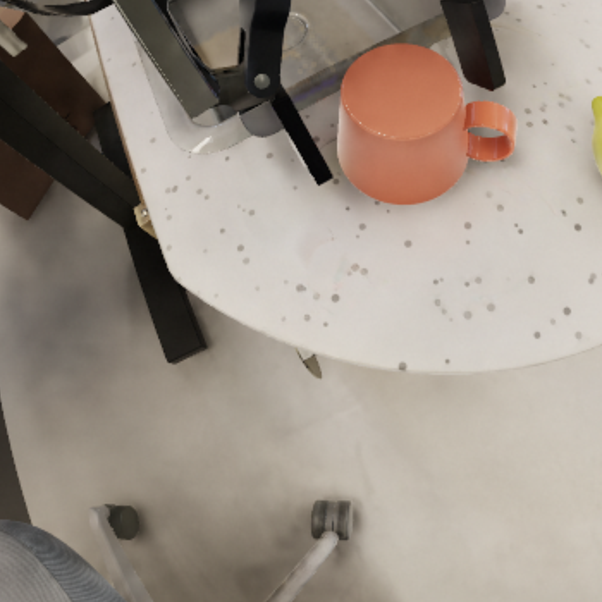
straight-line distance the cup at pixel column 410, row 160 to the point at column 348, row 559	68.2 centimetres
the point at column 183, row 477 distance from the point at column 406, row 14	73.2 centimetres
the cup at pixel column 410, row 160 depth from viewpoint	15.9 centimetres
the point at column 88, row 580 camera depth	31.2 centimetres
